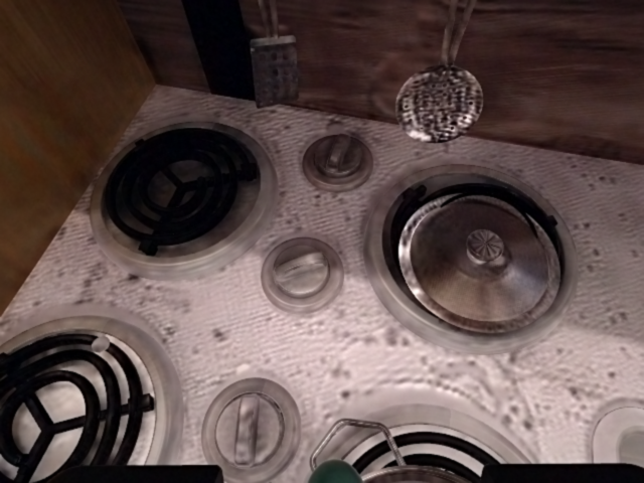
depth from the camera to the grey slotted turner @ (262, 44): 0.25 m.
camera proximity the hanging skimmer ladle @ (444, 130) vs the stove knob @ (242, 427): The stove knob.
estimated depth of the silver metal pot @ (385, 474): 0.17 m.
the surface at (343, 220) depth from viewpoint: 0.29 m.
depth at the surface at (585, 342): 0.24 m.
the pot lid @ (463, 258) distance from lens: 0.24 m.
